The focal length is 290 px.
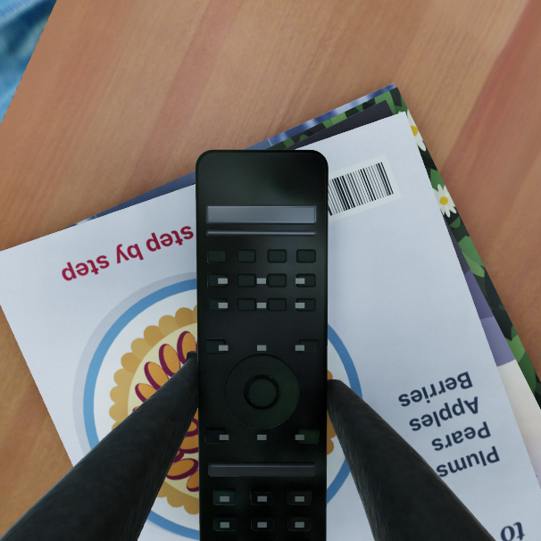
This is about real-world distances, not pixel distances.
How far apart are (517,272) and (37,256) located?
0.809ft

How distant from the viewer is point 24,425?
17.8 cm

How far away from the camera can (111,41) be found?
147 millimetres

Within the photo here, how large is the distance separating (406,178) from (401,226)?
0.077 ft

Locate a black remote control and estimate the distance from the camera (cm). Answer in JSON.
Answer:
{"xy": [248, 337], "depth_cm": 9.9}

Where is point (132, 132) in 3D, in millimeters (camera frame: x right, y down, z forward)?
(-72, -74, 154)

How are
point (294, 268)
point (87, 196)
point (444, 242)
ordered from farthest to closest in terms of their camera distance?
point (87, 196)
point (444, 242)
point (294, 268)

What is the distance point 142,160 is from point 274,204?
0.102 meters

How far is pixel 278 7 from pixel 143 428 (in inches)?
7.48

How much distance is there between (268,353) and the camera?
0.325ft

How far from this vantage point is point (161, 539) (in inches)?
6.49

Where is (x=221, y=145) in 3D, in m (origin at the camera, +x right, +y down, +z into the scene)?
(-0.025, -0.067, 0.152)

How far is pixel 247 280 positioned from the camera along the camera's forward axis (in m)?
0.095

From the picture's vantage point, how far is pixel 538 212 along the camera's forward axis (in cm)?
14.9

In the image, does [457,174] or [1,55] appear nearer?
[457,174]

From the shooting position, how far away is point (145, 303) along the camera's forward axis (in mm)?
149

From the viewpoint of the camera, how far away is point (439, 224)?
136 mm
